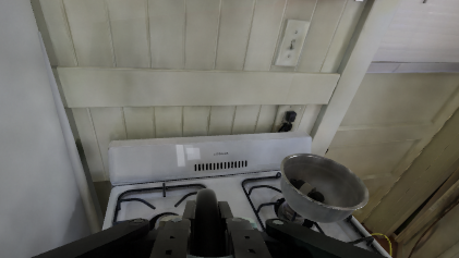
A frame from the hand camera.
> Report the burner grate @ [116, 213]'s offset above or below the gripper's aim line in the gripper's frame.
Down: 4.5 inches.
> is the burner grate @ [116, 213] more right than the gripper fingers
No.
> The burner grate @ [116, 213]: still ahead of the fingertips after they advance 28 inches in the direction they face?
No.
